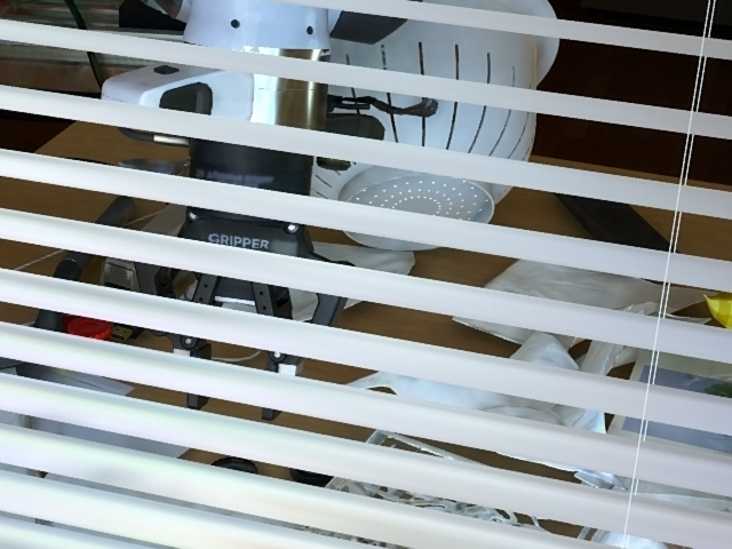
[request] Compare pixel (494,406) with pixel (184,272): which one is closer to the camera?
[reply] Pixel (494,406).
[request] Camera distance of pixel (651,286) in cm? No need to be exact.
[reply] ~120 cm.
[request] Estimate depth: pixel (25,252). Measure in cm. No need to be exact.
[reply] ~122 cm.
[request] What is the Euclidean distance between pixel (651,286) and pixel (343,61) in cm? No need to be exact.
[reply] ~30 cm.
